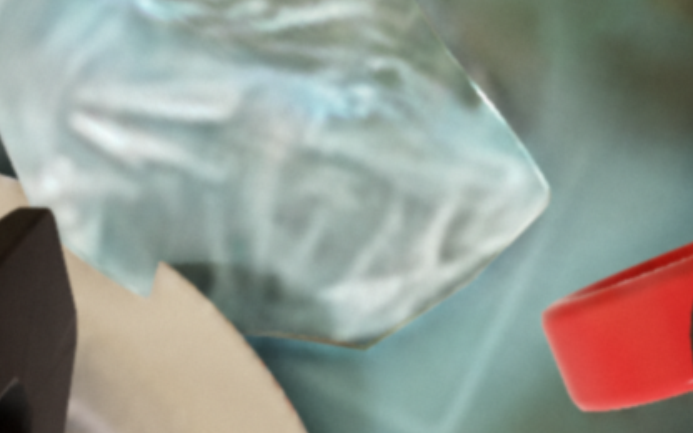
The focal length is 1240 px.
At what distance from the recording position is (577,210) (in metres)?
0.267

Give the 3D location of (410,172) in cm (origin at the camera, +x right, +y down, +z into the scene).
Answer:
(1.3, -0.9, 24.8)

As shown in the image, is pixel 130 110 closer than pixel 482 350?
Yes

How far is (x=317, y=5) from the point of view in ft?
0.845

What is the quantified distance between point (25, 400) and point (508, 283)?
181 millimetres

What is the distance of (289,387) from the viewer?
0.272m

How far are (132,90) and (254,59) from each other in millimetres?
25

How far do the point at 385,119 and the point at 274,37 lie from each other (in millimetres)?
28

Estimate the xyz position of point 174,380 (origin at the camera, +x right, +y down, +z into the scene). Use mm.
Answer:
(-36, 34, 258)

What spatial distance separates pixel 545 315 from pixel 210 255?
78 mm

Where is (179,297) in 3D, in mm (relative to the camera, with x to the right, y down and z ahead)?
(-34, 16, 253)

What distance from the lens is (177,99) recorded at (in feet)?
0.805

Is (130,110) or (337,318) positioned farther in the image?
(337,318)

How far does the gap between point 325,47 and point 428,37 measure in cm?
2.3

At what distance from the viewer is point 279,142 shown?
24.5 cm

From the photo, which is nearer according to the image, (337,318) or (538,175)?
(538,175)

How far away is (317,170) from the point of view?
0.805 feet

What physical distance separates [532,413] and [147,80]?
4.22 inches

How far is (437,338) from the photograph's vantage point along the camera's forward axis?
269mm

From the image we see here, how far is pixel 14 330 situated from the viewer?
0.305 feet

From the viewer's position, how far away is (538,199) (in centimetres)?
24.5
